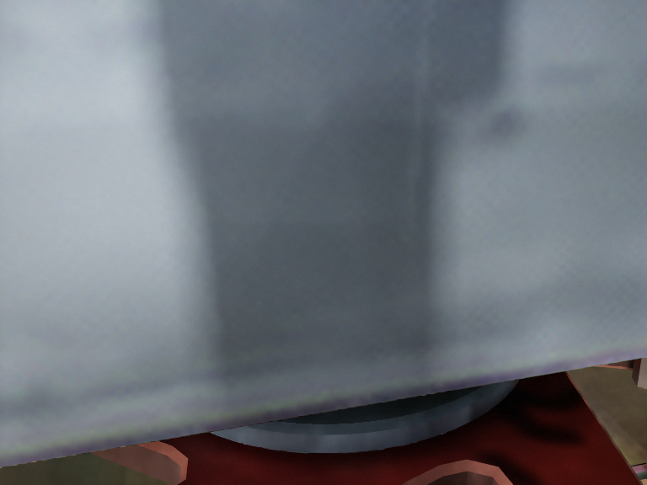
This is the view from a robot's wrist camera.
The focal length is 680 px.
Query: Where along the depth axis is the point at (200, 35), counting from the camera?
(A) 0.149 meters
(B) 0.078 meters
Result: B
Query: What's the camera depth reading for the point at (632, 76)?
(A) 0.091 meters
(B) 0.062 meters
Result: A
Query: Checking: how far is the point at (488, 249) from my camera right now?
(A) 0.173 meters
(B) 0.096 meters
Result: B
